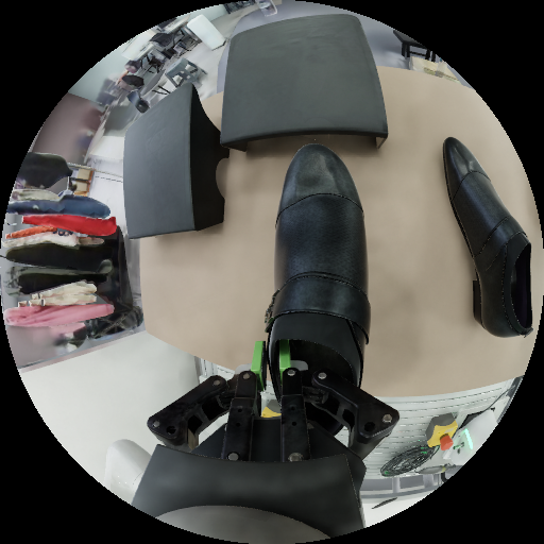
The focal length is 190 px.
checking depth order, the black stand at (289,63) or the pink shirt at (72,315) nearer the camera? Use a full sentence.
Measured from the camera, the closer of the black stand at (289,63) and the pink shirt at (72,315) is the black stand.
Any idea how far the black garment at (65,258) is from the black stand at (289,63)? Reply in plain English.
Straight-line distance, the black garment at (65,258) to the black stand at (289,63): 46.3 inches.
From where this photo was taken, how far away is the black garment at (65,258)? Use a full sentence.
Measured from the camera, the black garment at (65,258) is 21.2 inches away.
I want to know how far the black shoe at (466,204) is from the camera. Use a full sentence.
The photo places the black shoe at (466,204) at a depth of 5.0 inches.
